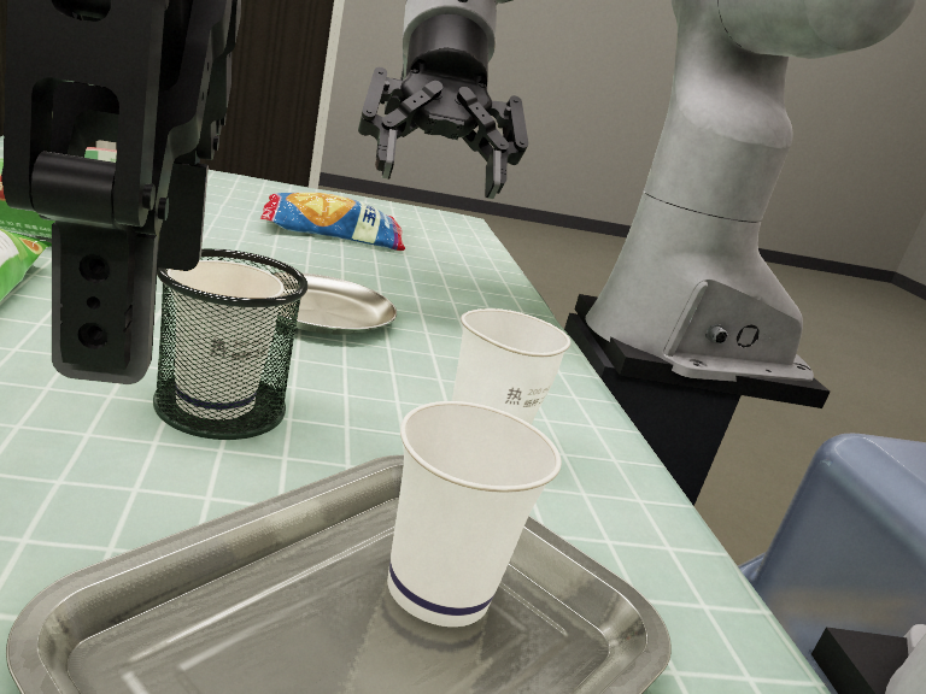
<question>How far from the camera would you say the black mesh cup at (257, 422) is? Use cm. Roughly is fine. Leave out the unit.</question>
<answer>48</answer>
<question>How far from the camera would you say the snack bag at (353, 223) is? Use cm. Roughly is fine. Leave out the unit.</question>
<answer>90</answer>
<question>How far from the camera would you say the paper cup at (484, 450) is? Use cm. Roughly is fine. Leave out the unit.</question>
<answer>38</answer>
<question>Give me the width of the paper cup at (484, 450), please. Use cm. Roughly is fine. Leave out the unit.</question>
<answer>6</answer>
